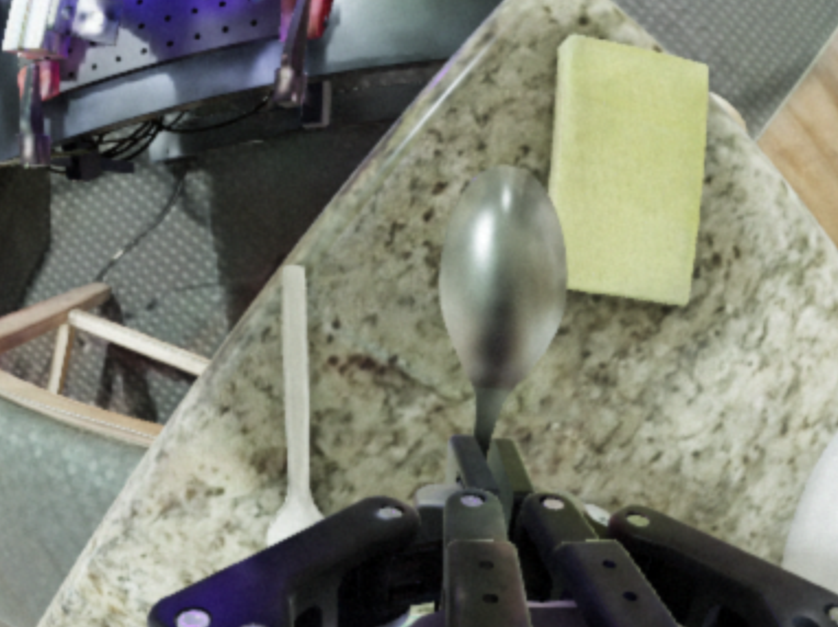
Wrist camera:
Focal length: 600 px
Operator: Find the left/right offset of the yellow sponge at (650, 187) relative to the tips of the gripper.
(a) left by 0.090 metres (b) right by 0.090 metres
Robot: (b) right by 0.090 metres
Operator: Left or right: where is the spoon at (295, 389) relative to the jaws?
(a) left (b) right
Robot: (a) left
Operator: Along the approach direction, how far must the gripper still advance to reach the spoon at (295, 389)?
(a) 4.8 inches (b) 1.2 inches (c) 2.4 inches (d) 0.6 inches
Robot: (a) 4.8 inches
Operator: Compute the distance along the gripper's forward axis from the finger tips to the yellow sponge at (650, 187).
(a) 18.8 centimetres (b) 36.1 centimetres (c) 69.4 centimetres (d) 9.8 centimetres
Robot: (d) 9.8 centimetres
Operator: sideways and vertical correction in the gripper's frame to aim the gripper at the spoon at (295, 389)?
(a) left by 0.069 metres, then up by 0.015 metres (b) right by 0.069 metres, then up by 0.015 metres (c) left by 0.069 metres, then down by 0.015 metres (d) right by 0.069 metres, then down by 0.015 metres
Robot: (c) left by 0.069 metres, then down by 0.015 metres
